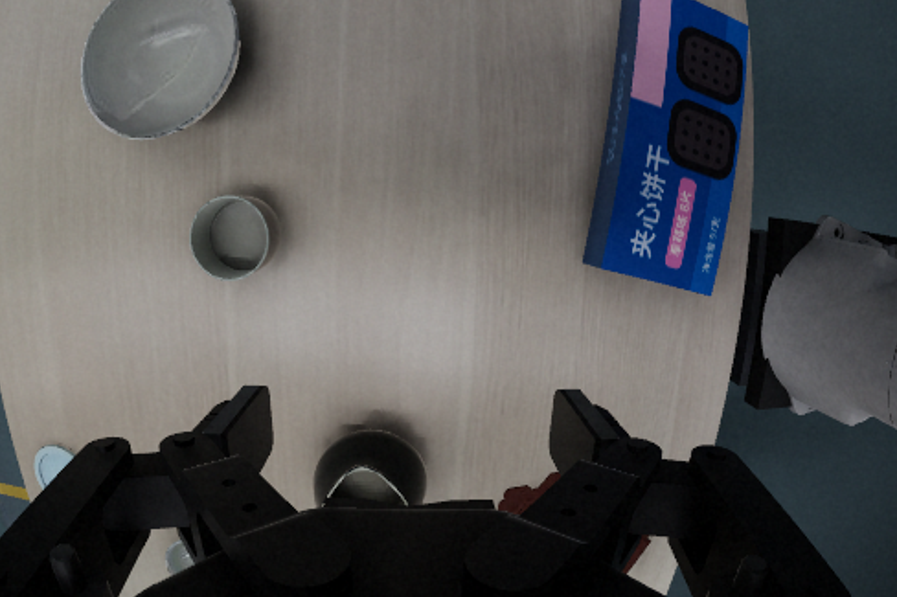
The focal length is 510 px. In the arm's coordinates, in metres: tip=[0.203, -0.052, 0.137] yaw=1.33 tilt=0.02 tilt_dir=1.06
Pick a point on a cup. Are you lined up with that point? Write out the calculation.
Cup: pixel (225, 225)
Spot straight below the gripper: (406, 287)
Offset right in the image ≈ -0.135 m
Offset up in the image ≈ 0.049 m
Image right, in the arm's axes = (cos(yaw), sin(yaw)) = (cos(1.33), sin(1.33)) = (0.238, 0.971)
Image up, in the arm's axes = (-sin(yaw), cos(yaw)) = (-0.971, 0.238)
Move = offset right · image right + offset up · image up = -0.135 · (0.238, 0.971) + 0.049 · (-0.971, 0.238) = (-0.080, -0.119) m
New position = tip + move = (0.203, -0.052) + (-0.080, -0.119) = (0.123, -0.171) m
Length of the move = √((-0.080)² + (-0.119)²) = 0.143 m
Lined up (within 0.02 m)? 0.143 ≥ 0.02, so no
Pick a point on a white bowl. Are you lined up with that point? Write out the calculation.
White bowl: pixel (142, 52)
Spot straight below the gripper: (406, 287)
Offset right in the image ≈ -0.204 m
Offset up in the image ≈ 0.192 m
Image right, in the arm's axes = (cos(yaw), sin(yaw)) = (cos(1.33), sin(1.33)) = (0.238, 0.971)
Image up, in the arm's axes = (-sin(yaw), cos(yaw)) = (-0.971, 0.238)
Move = offset right · image right + offset up · image up = -0.204 · (0.238, 0.971) + 0.192 · (-0.971, 0.238) = (-0.235, -0.152) m
New position = tip + move = (0.203, -0.052) + (-0.235, -0.152) = (-0.032, -0.204) m
Length of the move = √((-0.235)² + (-0.152)²) = 0.280 m
Lined up (within 0.02 m)? 0.280 ≥ 0.02, so no
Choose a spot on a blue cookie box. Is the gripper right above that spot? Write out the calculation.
Blue cookie box: pixel (640, 230)
Spot straight below the gripper: (406, 287)
Offset right in the image ≈ 0.160 m
Offset up in the image ≈ 0.050 m
Image right, in the arm's axes = (cos(yaw), sin(yaw)) = (cos(1.33), sin(1.33)) = (0.238, 0.971)
Image up, in the arm's axes = (-sin(yaw), cos(yaw)) = (-0.971, 0.238)
Move = offset right · image right + offset up · image up = 0.160 · (0.238, 0.971) + 0.050 · (-0.971, 0.238) = (-0.010, 0.167) m
New position = tip + move = (0.203, -0.052) + (-0.010, 0.167) = (0.193, 0.115) m
Length of the move = √((-0.010)² + 0.167²) = 0.167 m
Lined up (within 0.02 m)? 0.167 ≥ 0.02, so no
